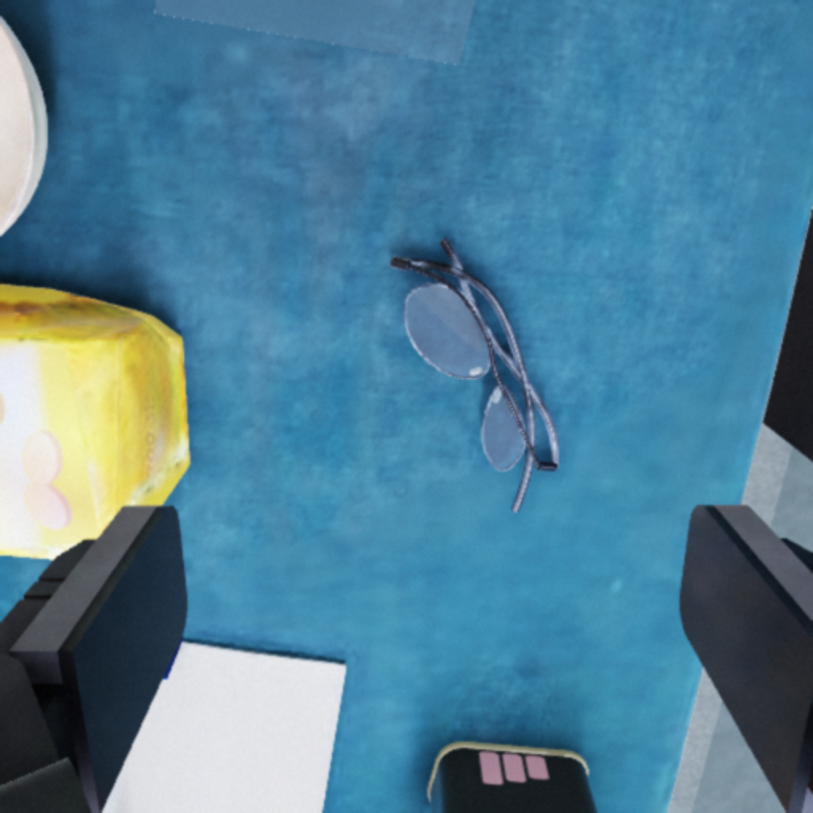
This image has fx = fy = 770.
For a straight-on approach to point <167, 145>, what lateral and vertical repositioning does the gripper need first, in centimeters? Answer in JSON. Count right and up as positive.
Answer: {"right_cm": -10.7, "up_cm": 5.9}
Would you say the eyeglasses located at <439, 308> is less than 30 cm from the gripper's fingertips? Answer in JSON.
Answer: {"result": true}
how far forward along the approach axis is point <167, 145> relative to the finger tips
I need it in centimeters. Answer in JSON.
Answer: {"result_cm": 24.2}
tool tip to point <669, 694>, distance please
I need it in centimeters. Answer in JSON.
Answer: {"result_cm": 36.3}
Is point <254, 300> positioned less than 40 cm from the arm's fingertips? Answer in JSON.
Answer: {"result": true}
